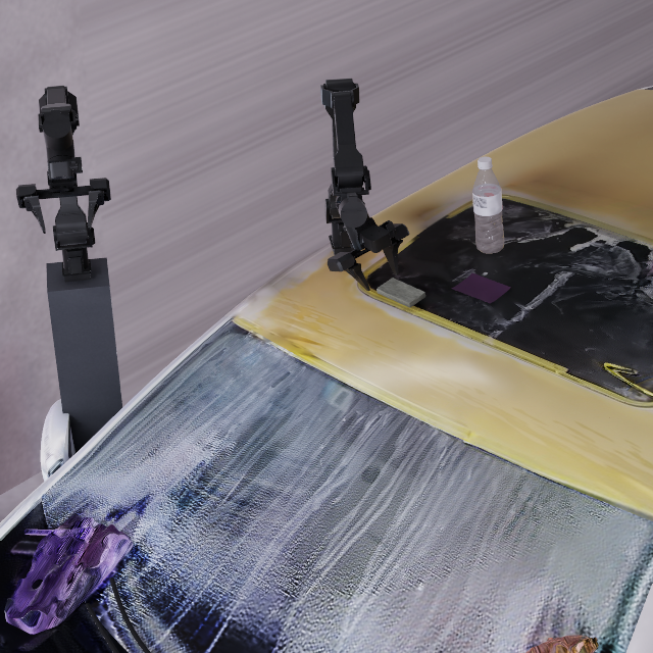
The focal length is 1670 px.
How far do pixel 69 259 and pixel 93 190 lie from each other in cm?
40.2

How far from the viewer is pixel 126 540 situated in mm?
3431

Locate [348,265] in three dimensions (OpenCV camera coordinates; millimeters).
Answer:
(47, -130, 3563)

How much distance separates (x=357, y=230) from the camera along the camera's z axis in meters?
3.567

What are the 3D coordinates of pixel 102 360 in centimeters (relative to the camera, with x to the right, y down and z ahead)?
(-51.8, 7.9, 386.3)

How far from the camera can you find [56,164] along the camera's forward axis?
332.5 cm

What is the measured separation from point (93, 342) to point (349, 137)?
0.773 m

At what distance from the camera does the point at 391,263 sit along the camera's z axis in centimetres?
364.7

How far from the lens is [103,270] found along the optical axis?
3.833m

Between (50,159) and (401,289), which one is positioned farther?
(401,289)

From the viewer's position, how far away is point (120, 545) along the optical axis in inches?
134.92

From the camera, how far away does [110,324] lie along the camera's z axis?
3.820 metres

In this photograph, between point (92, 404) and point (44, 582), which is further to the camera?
point (92, 404)

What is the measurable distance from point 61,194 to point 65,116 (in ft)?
0.519

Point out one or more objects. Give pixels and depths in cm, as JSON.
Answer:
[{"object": "grey sanding block", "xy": [396, 289], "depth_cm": 367.9}, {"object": "clear plastic bottle", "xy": [490, 185], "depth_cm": 368.7}, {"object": "purple cloth", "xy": [70, 568], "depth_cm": 346.1}, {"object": "purple sandpaper sheet", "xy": [484, 292], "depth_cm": 364.3}]

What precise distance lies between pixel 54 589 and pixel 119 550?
16.0 centimetres

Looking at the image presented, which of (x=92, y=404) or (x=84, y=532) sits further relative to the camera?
(x=92, y=404)

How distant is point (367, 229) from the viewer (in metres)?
3.574
